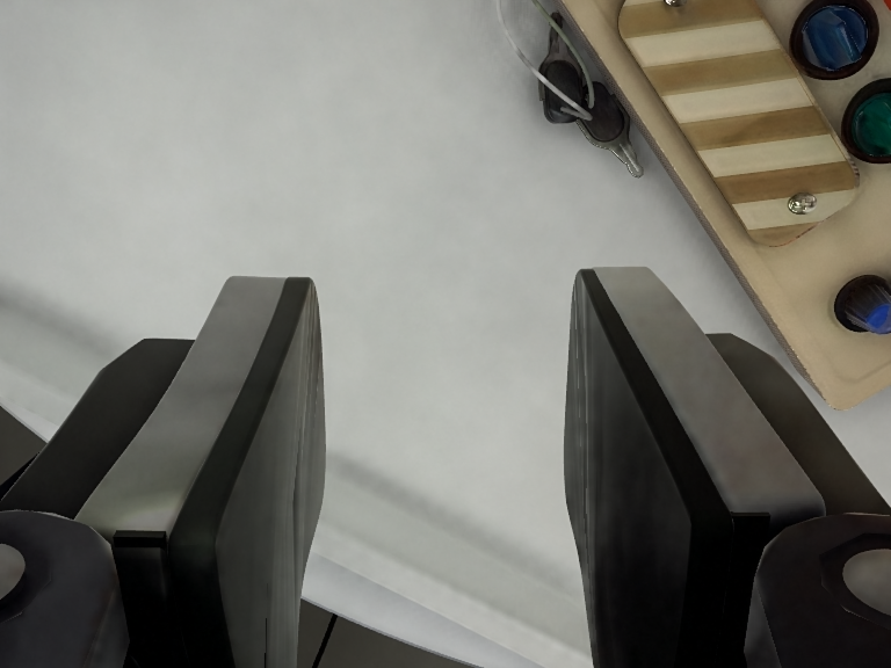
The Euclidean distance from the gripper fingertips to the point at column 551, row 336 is 9.2 in.
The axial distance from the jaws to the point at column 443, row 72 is 8.9 in.
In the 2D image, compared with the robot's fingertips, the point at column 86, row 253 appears higher.
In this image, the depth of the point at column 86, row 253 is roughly 12.3 in.
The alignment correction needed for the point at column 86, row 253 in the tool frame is 4.8 in to the left and 2.6 in down.
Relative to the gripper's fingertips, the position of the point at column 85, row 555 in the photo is lower.
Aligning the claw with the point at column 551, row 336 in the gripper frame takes 1.4 in to the right and 3.6 in down.
